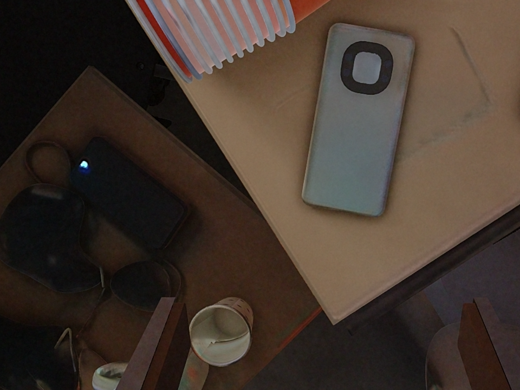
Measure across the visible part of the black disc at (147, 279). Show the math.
Physical size ≈ 6.7 cm
Endpoints: (123, 302), (161, 266)
Size in pixels = √((161 - 123)² + (302 - 266)²) = 52 px
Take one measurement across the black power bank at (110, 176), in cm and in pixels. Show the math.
Physical size ≈ 7.5 cm
Endpoints: (95, 204), (126, 151)
Size in pixels = √((126 - 95)² + (204 - 151)²) = 61 px
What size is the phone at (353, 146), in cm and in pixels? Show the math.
Physical size ≈ 16.1 cm
Endpoints: (343, 211), (373, 28)
Size in pixels = √((373 - 343)² + (211 - 28)²) = 185 px
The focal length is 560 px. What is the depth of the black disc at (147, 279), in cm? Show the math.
Depth = focal length × physical size / size in pixels = 560 × 6.7 / 52 = 72.2 cm
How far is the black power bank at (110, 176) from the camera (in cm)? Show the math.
Depth = focal length × physical size / size in pixels = 560 × 7.5 / 61 = 68.9 cm
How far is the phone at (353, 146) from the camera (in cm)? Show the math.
Depth = focal length × physical size / size in pixels = 560 × 16.1 / 185 = 48.7 cm
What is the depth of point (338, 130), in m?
0.491
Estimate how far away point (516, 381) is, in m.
0.123
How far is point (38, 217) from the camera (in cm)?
68.9
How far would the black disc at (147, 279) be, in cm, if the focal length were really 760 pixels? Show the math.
Depth = focal length × physical size / size in pixels = 760 × 6.7 / 52 = 97.9 cm
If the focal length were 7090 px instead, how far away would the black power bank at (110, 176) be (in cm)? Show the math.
Depth = focal length × physical size / size in pixels = 7090 × 7.5 / 61 = 871.7 cm
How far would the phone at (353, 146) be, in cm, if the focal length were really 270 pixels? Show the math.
Depth = focal length × physical size / size in pixels = 270 × 16.1 / 185 = 23.5 cm
